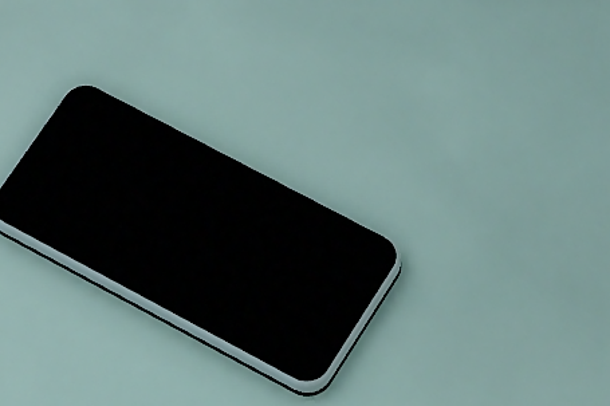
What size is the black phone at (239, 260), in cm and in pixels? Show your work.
True size ≈ 15.3 cm
Opposite edges: (28, 147), (365, 329)
Apparent size = √((365 - 28)² + (329 - 147)²) = 383 px
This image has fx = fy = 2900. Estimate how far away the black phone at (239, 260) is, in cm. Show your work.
Distance = focal length × true size / apparent size = 2900 × 15.3 / 383 = 115.8 cm
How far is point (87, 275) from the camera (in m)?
1.12
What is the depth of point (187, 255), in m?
1.11
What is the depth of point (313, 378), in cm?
108.8
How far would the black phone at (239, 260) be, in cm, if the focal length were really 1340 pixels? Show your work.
Distance = focal length × true size / apparent size = 1340 × 15.3 / 383 = 53.5 cm
